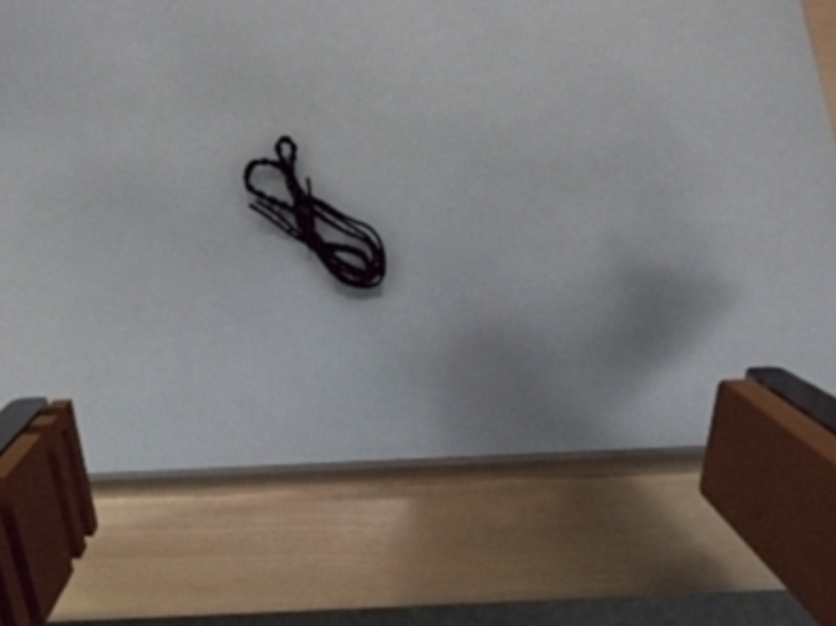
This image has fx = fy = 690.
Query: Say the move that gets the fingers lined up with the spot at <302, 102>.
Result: 2.0 cm left, then 3.3 cm up
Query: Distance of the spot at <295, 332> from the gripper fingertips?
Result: about 18.1 cm
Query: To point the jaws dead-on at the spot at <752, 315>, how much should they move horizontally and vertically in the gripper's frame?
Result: 14.5 cm right, then 3.8 cm down
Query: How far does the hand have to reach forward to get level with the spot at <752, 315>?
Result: about 17.2 cm
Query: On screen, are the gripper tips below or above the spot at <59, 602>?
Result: above
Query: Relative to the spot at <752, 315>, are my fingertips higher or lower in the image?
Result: lower
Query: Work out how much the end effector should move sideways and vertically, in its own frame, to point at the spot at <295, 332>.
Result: 2.1 cm left, then 4.5 cm down
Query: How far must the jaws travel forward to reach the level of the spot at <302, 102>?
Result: about 23.2 cm
